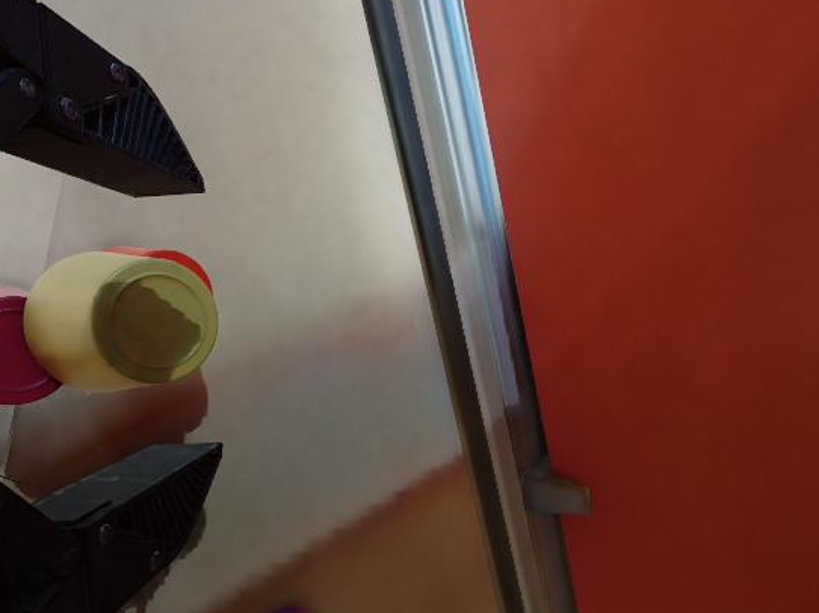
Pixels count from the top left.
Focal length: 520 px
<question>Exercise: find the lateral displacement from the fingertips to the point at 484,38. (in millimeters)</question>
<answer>Right: 122 mm</answer>
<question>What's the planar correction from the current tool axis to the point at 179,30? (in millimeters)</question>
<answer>Left: 107 mm, then up: 208 mm</answer>
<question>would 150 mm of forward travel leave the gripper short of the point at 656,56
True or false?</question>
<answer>True</answer>
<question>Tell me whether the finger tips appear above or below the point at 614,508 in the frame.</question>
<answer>Above</answer>
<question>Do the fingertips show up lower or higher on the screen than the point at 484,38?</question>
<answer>Lower</answer>
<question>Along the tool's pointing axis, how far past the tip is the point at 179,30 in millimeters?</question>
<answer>~190 mm</answer>
